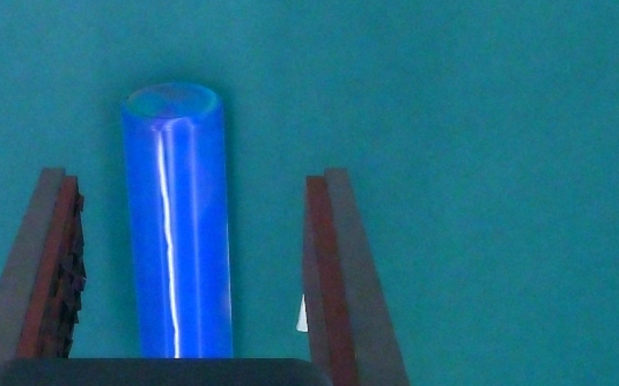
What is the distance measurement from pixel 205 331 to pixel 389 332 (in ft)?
0.254

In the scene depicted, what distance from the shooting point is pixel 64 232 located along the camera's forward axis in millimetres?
158

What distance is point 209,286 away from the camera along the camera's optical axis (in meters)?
0.206

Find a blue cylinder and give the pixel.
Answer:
(168, 193)

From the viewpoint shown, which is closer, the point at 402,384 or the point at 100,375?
the point at 100,375

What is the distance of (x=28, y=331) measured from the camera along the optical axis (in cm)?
13.6

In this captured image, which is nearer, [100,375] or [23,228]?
[100,375]

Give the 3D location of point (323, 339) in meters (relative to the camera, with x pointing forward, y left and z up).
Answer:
(0.144, -0.002, -0.019)

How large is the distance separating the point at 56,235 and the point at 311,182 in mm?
40

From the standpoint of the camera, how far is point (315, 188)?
0.556 feet

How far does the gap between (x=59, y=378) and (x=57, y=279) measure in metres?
0.084

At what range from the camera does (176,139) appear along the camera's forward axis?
0.189 m

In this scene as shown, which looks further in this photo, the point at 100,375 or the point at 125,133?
the point at 125,133

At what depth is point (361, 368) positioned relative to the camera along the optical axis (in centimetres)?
13.2

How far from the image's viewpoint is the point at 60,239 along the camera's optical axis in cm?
15.4

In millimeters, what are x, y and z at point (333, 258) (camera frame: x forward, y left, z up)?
(153, -3, -9)

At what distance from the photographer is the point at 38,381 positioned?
6.8cm

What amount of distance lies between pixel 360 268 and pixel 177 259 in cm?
5.9
